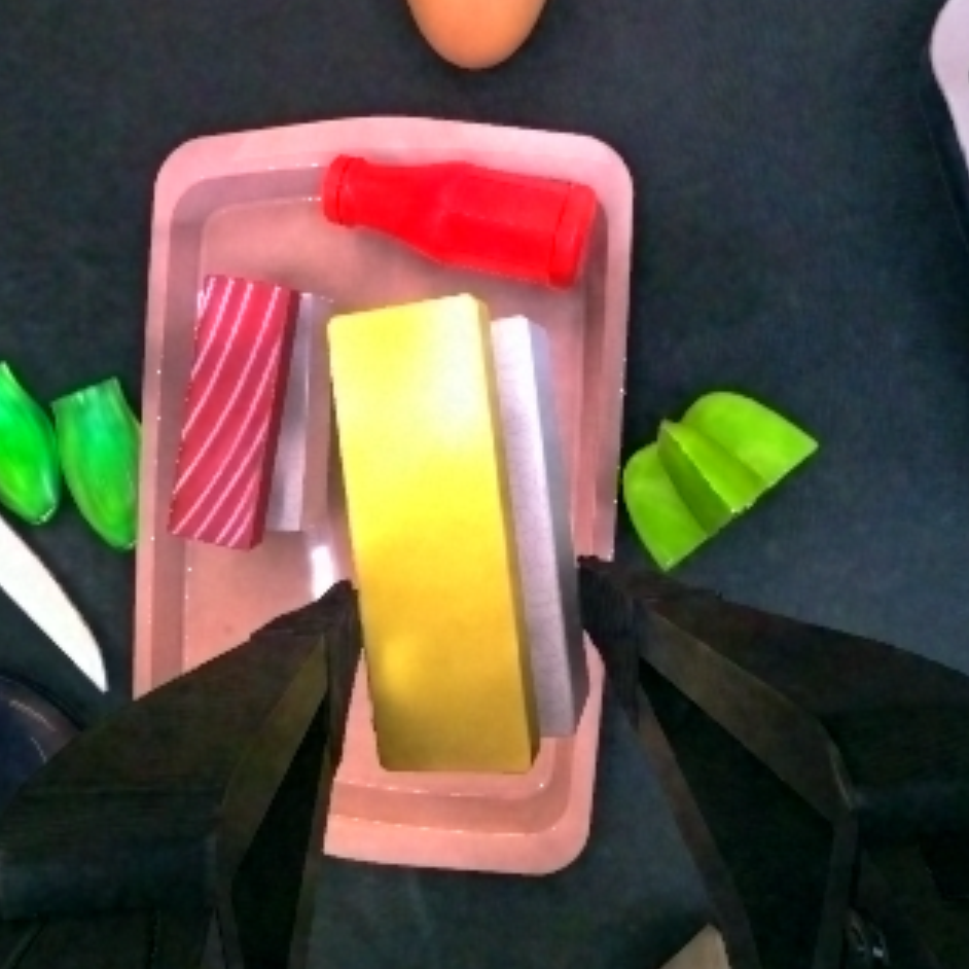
(1) Which object has the greater depth, the toy omelette slice at (x=461, y=714) or the red toy ketchup bottle at (x=470, y=214)?
Solution: red toy ketchup bottle
(2) how wide would u say the toy omelette slice at (x=461, y=714) is
Give it in cm. Leave out the unit.
Solution: 2.7
(3) From the image, estimate how long the toy omelette slice at (x=461, y=714) really is. Give it in cm. Leave out the unit.
Solution: 7.5
(4) What is the Euclidean distance between the red toy ketchup bottle at (x=470, y=214) and the toy omelette slice at (x=461, y=714)? Give it in cm. Leave out the unit.
Solution: 13.5
